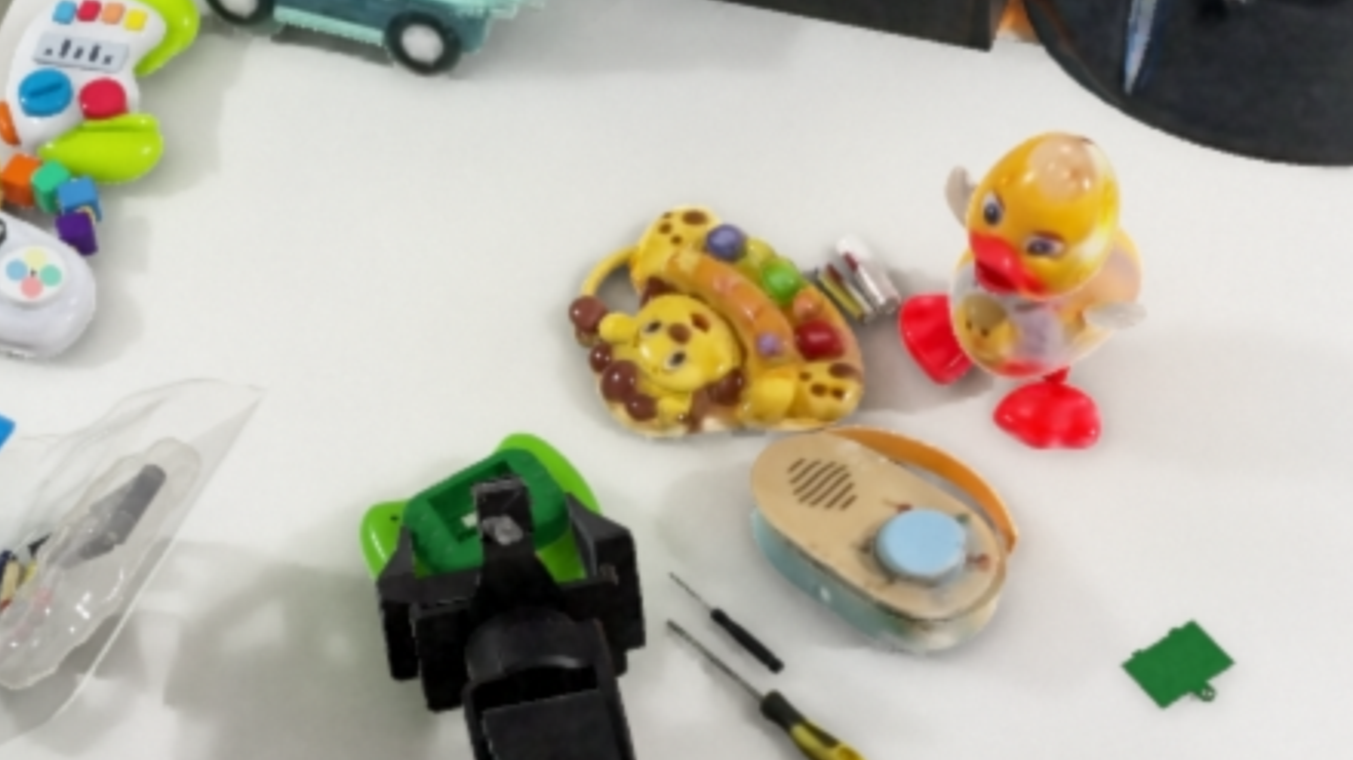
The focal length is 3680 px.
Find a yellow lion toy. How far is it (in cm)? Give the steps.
Position in the image: (751, 306)
Opposite edges: (618, 419), (802, 278)
Size in pixels = √((802 - 618)² + (419 - 278)²) = 232 px
Real size ≈ 12.9 cm
Depth = focal length × real size / size in pixels = 3680 × 12.9 / 232 = 204.6 cm
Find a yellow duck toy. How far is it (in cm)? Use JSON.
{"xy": [1050, 216], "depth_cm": 180.6}
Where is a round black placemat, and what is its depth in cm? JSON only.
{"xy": [1302, 32], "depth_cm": 205.9}
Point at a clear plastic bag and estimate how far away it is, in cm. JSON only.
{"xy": [69, 515], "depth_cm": 185.2}
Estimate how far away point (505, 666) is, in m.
1.757
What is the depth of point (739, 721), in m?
1.864
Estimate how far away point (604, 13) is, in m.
2.135
